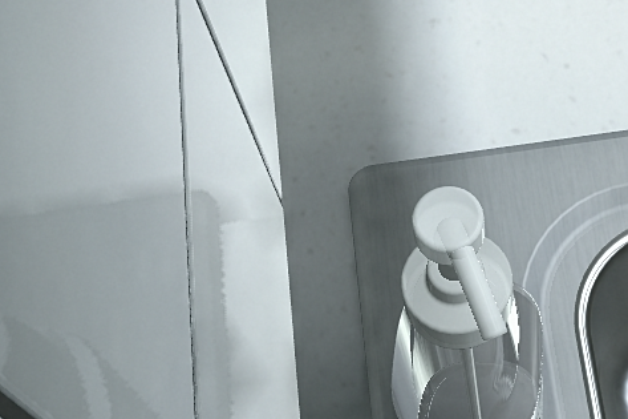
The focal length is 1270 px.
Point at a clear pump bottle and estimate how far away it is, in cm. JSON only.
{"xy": [466, 315], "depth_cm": 38.4}
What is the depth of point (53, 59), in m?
0.268
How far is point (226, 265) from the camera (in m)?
0.434
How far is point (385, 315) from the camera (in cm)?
57.9
